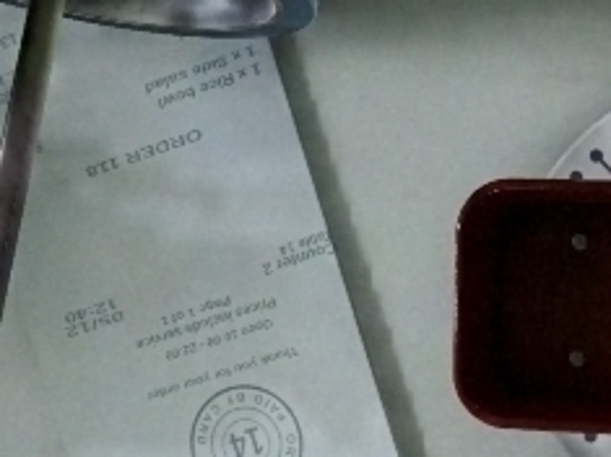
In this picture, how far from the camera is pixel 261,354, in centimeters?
approx. 37.1 centimeters
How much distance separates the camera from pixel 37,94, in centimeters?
approx. 27.4 centimeters
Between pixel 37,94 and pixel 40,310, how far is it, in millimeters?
approx. 123 millimeters
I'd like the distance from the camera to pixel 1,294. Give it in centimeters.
approx. 27.1 centimeters
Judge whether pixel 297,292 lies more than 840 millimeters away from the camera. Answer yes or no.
no
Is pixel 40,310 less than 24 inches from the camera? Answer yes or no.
yes
